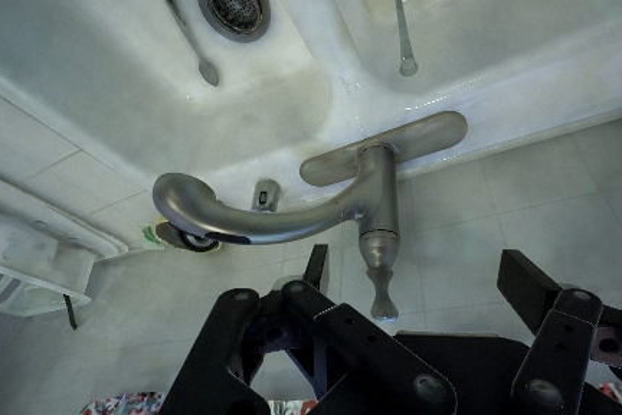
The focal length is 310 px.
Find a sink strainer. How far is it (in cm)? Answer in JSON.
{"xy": [252, 20], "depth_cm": 54.0}
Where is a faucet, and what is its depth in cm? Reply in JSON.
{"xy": [195, 208], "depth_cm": 28.6}
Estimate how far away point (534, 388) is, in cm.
6.8
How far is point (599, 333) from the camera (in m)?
0.104
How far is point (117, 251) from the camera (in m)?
0.746
